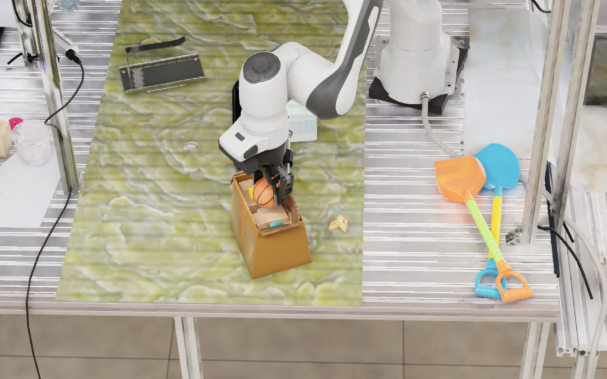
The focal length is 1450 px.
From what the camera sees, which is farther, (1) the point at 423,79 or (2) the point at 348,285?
(1) the point at 423,79

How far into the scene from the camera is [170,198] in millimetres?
3065

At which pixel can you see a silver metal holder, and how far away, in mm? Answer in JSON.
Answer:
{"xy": [182, 65], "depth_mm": 3350}

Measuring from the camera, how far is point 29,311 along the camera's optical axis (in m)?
2.901

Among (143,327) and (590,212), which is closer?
(590,212)

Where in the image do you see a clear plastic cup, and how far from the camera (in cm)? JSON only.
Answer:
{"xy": [33, 144], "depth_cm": 317.6}

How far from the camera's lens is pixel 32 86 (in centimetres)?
331.6

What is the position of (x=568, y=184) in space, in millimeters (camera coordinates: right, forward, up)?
(539, 2937, 10)

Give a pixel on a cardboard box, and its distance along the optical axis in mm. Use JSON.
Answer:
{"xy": [280, 256], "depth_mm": 2883}

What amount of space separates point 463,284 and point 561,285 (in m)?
0.259

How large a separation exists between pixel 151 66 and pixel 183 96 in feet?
0.422

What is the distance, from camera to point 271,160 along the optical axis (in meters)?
2.720

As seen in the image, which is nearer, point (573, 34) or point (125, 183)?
point (125, 183)

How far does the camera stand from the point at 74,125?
322.5cm

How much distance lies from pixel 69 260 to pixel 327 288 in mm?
533

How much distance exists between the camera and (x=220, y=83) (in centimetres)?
330.9

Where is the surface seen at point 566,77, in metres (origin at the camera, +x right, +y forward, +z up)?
(0.626, 3.441, 0.267)

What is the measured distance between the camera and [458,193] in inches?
118.28

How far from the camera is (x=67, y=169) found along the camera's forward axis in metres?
3.035

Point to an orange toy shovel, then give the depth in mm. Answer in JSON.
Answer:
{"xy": [451, 172], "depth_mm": 3039}

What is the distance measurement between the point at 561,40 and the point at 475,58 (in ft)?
2.560
